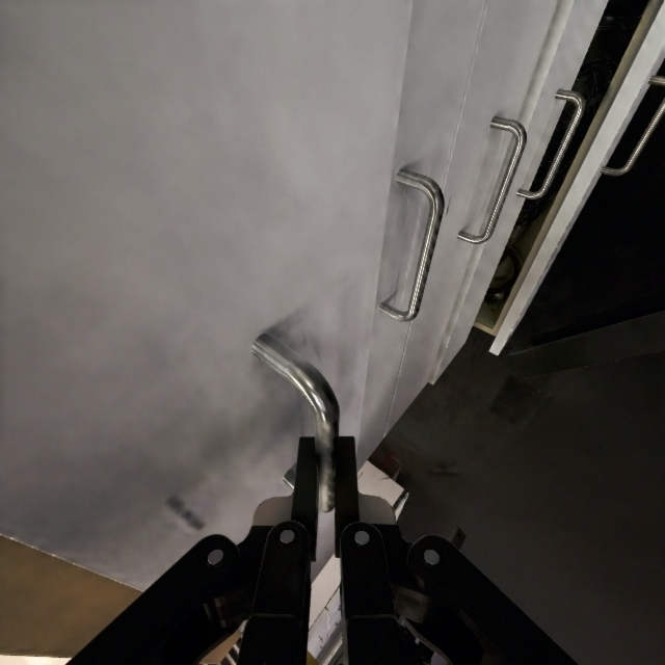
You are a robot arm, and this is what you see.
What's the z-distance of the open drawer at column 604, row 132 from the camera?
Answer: roughly 40.2 cm
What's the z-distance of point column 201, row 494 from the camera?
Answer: roughly 12.4 cm
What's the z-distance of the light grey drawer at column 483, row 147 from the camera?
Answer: roughly 29.2 cm
